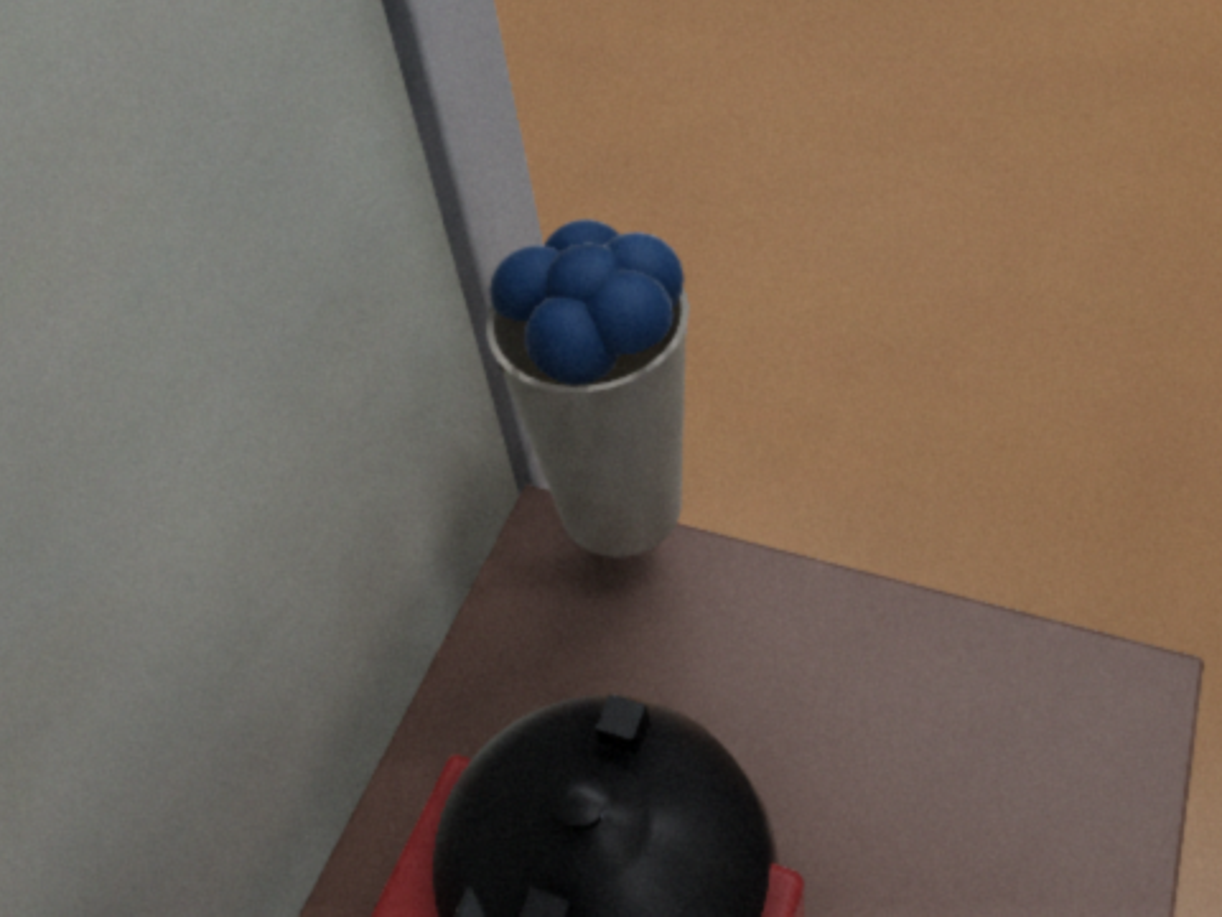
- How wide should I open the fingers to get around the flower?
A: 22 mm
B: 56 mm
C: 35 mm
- B
